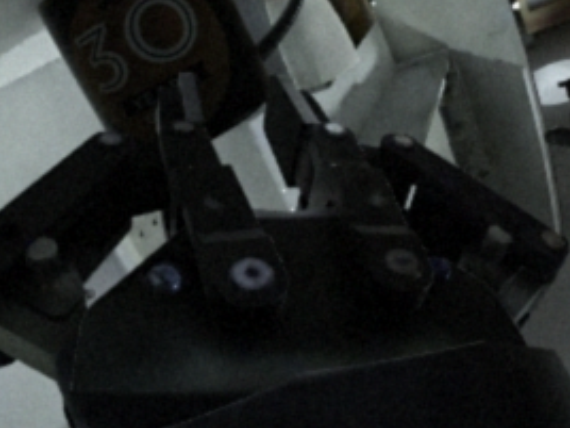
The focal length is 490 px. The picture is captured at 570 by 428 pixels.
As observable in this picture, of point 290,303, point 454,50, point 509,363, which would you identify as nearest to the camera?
point 509,363

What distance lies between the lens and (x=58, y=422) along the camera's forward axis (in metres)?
0.680

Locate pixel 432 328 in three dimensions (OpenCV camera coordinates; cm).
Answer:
(2.5, 2.0, 8.0)

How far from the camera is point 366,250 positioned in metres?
0.083

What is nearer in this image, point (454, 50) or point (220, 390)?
point (220, 390)

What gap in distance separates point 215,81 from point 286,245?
0.128m

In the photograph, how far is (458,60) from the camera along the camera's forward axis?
1.916 m

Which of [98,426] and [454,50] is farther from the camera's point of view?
[454,50]

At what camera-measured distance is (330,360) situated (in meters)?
0.073

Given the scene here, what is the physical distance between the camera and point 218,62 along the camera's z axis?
0.654ft

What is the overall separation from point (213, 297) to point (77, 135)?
765 mm

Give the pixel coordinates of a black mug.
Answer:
(179, 22)

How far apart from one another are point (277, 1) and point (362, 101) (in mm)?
1356

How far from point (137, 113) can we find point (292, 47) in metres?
0.276

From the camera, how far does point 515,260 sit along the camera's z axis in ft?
0.348

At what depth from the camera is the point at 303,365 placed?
7.1cm

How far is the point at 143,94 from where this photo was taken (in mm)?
194

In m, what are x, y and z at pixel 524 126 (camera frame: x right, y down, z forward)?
(0.871, -0.257, 1.620)
